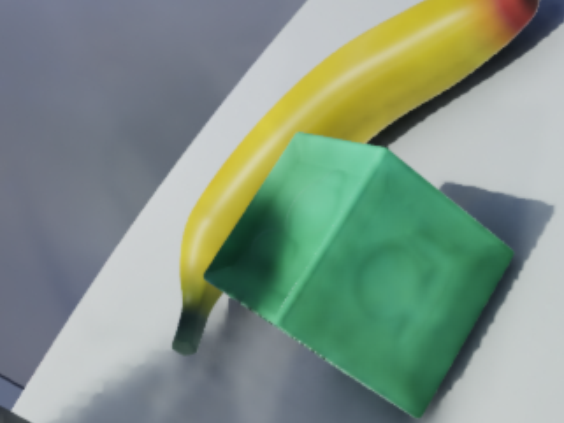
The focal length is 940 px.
A gripper closing on the green cube at pixel x=382, y=276 needs an opening of about 7cm.
The distance from the camera to the green cube at pixel x=382, y=276 is 25cm.
